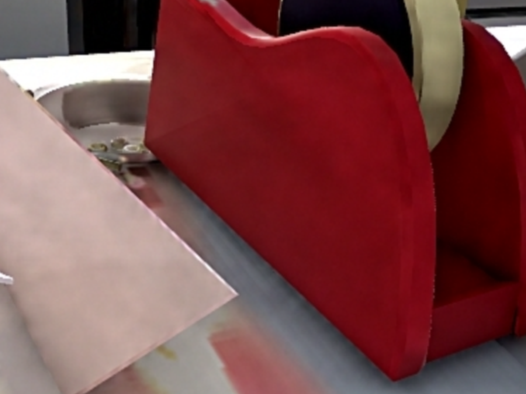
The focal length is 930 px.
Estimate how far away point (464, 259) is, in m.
0.35
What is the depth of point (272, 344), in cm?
32.0
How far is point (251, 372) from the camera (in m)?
0.31
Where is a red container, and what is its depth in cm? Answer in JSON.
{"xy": [393, 158], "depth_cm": 28.7}
